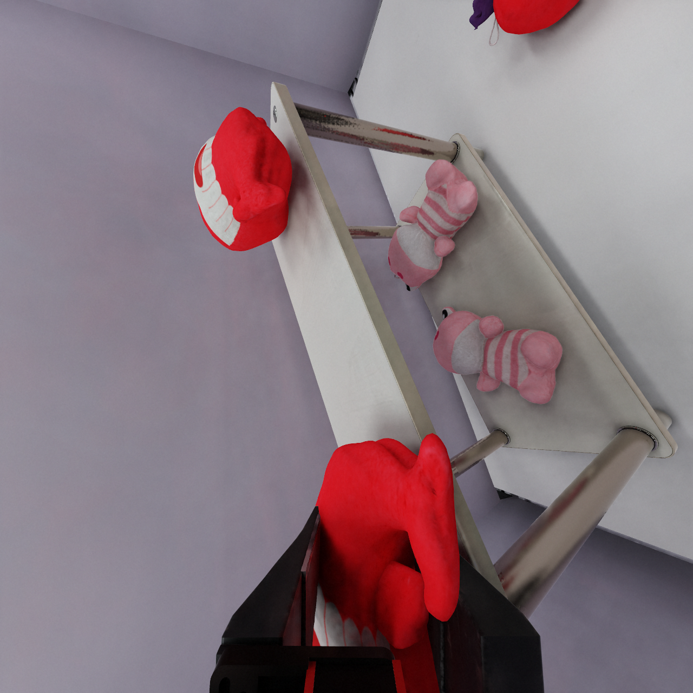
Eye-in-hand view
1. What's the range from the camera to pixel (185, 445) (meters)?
0.320m or so.
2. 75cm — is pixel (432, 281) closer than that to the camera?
yes
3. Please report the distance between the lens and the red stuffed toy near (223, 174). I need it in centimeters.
It's roughly 19.8cm from the lens.
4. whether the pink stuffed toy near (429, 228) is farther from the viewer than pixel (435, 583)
yes
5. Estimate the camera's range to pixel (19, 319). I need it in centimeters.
I'd say 28.9cm.
